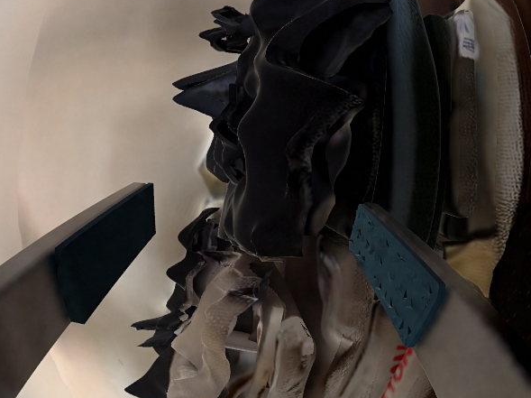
Query: How far is the spot at pixel (x=220, y=124) from my fingertips?
Result: ~0.145 m
Query: what's the in-plane offset to the black crumpled clothing located at (x=268, y=156) from the tool tip's line
Result: right 0.007 m, up 0.012 m
Query: In the wrist camera image, what side-to-side and up-down translation aligns the tool tip with the grey-brown folded shirt located at (x=464, y=180)?
Result: right 0.136 m, up 0.011 m
